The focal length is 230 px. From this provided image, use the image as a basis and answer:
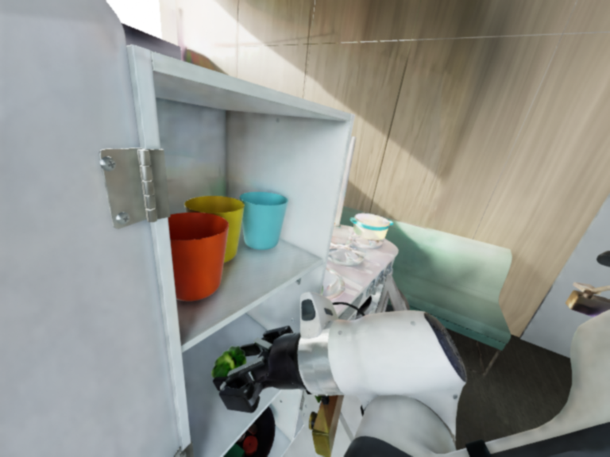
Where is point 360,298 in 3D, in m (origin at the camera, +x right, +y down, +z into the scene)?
(0.147, 0.187, 0.624)

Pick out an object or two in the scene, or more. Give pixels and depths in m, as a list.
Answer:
- container [360, 225]: 0.819 m
- light blue cup [268, 206]: 0.347 m

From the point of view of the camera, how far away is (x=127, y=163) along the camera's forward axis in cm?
13.3

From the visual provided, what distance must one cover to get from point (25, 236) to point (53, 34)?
0.083 meters

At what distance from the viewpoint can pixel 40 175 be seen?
9.9 centimetres

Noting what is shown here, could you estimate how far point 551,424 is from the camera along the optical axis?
161mm

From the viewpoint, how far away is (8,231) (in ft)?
0.307

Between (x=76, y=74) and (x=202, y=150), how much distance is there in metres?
0.361

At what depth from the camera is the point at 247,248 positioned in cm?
39.1

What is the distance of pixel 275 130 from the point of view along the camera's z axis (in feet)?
1.282

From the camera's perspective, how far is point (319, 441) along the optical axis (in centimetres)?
29.6

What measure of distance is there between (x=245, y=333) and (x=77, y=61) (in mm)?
525

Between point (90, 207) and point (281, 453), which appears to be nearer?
point (90, 207)

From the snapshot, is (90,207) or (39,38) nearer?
(39,38)

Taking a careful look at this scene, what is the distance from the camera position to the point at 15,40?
85 millimetres

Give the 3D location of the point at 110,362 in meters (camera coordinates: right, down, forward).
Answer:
(-0.126, 0.087, 0.152)

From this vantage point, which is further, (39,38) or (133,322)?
(133,322)

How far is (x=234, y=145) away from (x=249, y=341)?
1.352 feet
